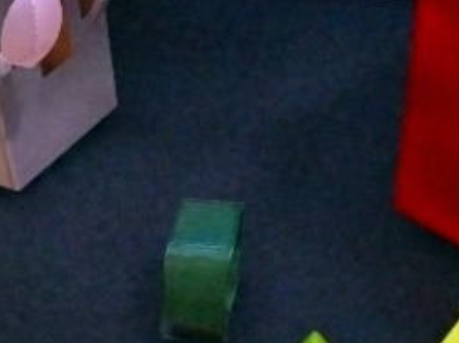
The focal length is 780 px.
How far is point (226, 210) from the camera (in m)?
0.247
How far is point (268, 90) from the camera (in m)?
0.365
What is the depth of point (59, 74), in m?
0.313
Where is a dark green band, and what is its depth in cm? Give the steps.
Pixel: (208, 226)
Edge pixels: (193, 340), (209, 200)
Size in the image = √((209 − 193)² + (340 − 200)²) = 141 px
True size ≈ 4.5 cm
Distance from the camera = focal length × true size ÷ size in the image = 780 × 4.5 ÷ 141 = 24.9 cm
